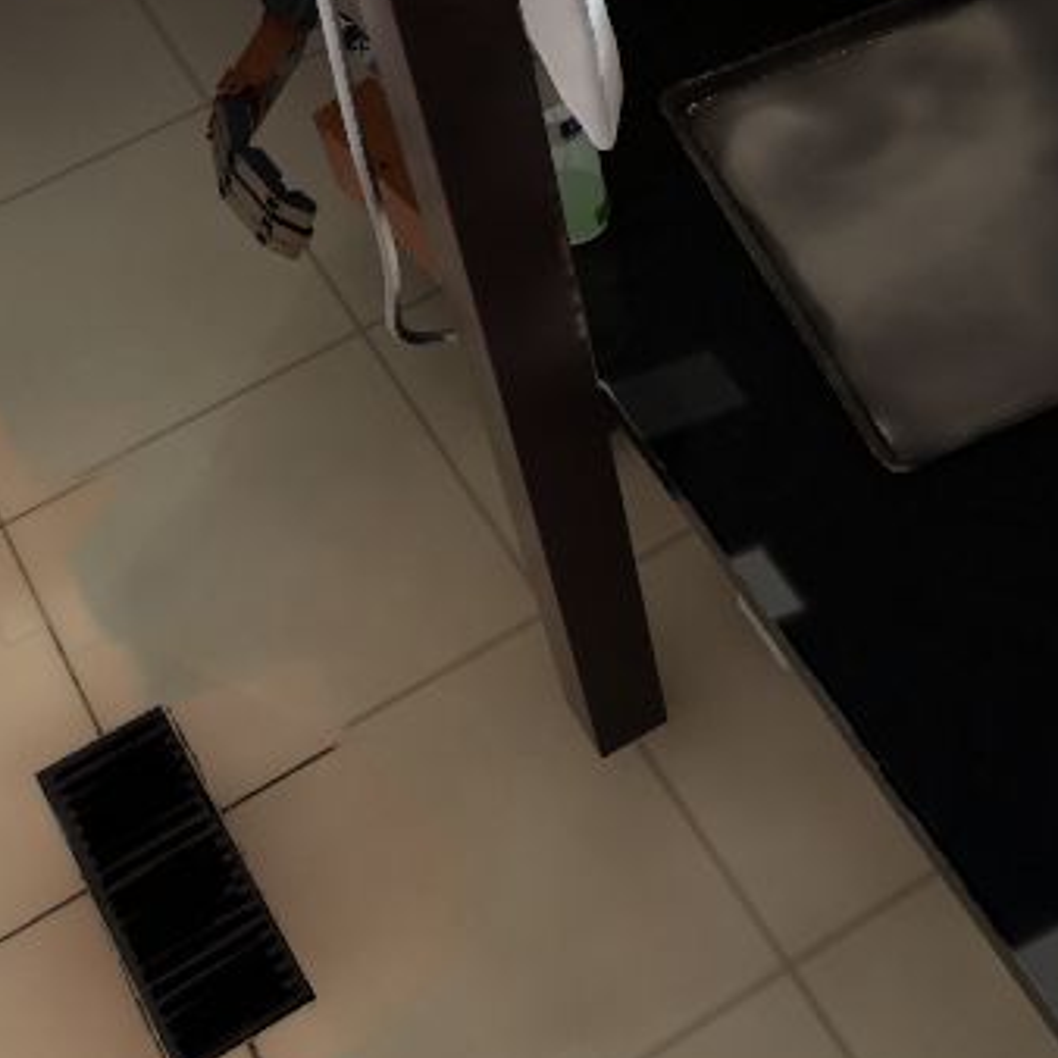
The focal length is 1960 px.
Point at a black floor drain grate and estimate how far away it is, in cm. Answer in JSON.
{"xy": [298, 990], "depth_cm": 247.1}
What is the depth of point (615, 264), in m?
2.10
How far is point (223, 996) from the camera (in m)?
2.48
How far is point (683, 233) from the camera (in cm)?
211.2
